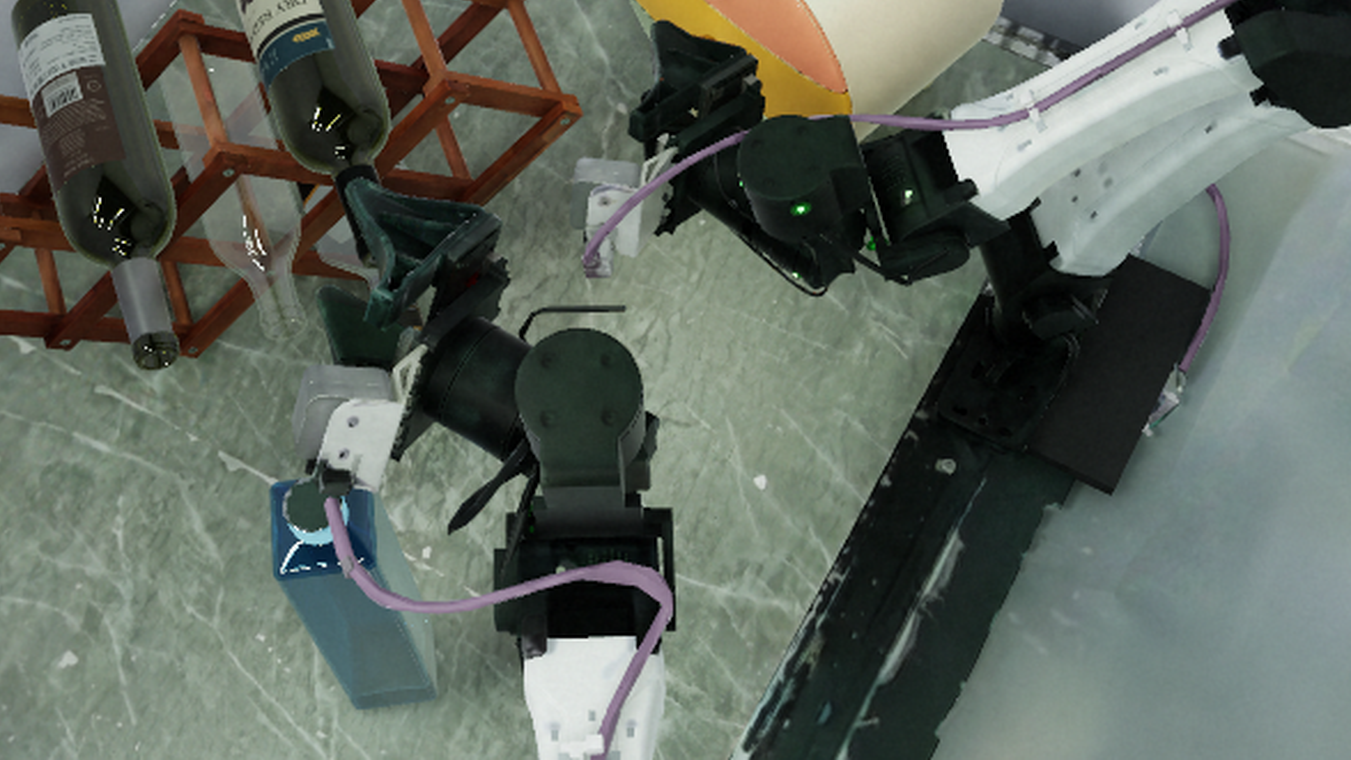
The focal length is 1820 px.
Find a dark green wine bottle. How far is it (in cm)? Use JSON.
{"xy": [118, 159], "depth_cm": 116.9}
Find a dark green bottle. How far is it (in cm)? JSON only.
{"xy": [297, 60], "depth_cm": 120.0}
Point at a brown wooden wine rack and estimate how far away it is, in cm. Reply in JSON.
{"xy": [42, 235], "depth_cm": 119.8}
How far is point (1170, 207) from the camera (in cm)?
116.0
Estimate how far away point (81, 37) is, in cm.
121.7
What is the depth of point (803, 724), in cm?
122.4
